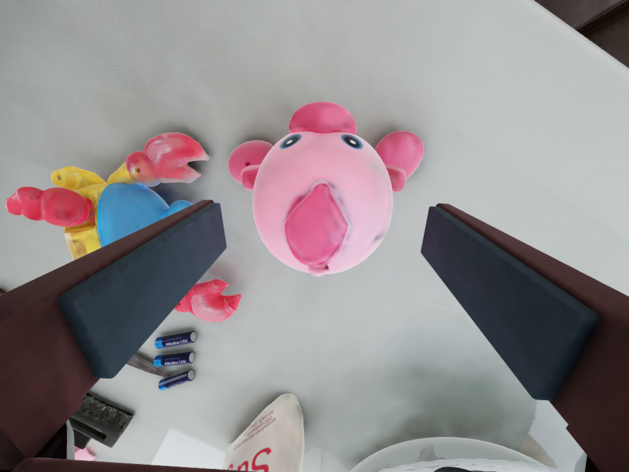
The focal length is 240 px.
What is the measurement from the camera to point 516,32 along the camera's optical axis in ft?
0.600

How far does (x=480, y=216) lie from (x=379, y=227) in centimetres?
18.9

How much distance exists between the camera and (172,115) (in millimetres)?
222

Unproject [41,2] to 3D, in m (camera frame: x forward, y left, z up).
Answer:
(0.202, 0.225, 0.192)

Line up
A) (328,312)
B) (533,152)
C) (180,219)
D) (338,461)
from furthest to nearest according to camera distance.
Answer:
(338,461) → (328,312) → (533,152) → (180,219)

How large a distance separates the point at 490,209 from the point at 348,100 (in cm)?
16.2

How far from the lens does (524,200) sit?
0.221 meters

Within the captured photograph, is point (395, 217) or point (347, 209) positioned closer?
point (347, 209)

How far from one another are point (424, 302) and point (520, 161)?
157mm

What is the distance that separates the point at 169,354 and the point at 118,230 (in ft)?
0.657

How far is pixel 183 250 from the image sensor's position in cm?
7.0

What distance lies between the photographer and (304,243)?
0.085m

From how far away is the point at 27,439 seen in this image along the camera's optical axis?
36 mm

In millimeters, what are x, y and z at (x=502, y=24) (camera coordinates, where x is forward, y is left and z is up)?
(182, -140, 157)

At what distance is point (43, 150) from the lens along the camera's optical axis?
0.242 meters

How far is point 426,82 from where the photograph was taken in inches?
7.79

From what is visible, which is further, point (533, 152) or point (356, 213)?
point (533, 152)
